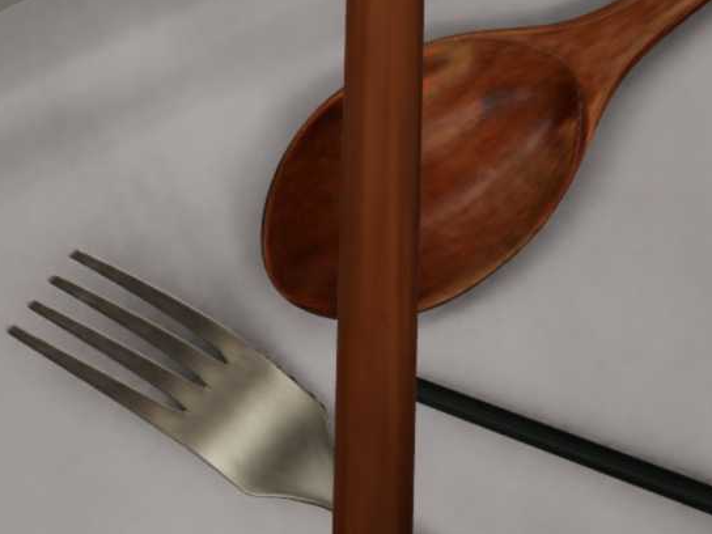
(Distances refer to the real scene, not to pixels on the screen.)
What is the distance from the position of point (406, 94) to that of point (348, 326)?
0.02 m

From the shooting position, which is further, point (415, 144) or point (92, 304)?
point (92, 304)

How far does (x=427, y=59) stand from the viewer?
211mm

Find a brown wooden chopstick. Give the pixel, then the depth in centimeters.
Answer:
(373, 51), 9.3 centimeters

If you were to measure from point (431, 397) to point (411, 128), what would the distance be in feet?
0.43

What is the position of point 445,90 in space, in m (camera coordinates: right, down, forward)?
(0.016, -0.032, 0.215)

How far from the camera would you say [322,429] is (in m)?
0.22

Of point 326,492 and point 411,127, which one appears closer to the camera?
point 411,127

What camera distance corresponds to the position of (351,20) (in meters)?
0.09

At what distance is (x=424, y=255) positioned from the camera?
217mm

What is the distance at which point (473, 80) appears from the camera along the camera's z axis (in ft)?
0.70

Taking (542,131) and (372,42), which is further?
(542,131)

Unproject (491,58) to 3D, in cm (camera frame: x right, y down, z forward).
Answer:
(2.4, -3.7, 21.2)

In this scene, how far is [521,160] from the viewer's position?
0.711 ft

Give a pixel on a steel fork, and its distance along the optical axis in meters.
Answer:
[248, 416], 0.222 meters

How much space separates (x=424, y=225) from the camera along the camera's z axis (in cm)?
21.9

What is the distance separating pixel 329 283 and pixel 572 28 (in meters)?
0.06

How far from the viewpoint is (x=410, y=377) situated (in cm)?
9.6

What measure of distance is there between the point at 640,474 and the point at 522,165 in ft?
0.20

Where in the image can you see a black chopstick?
(632,467)
